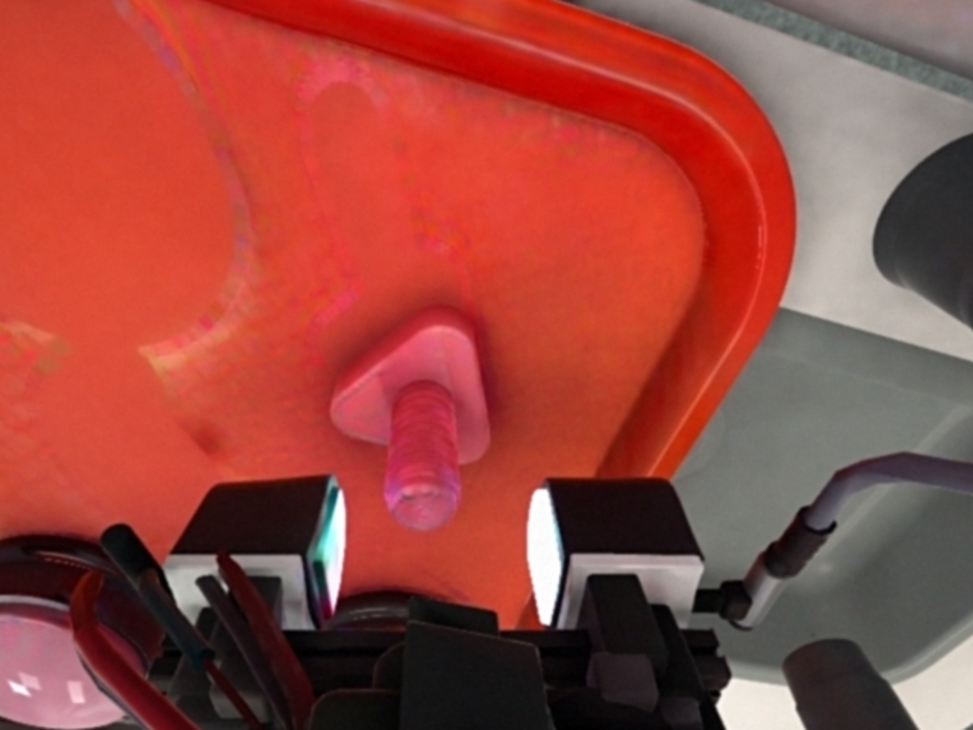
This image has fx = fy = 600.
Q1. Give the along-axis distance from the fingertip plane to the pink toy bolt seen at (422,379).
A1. Looks like 0.038 meters.

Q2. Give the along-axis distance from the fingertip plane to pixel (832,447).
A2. Looks like 0.121 meters.

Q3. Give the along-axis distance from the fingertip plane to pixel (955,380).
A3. Looks like 0.057 meters.

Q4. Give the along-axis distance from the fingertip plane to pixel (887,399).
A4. Looks like 0.121 meters.

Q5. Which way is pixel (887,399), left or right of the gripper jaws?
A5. Right, I think.

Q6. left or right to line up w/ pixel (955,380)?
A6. The answer is right.

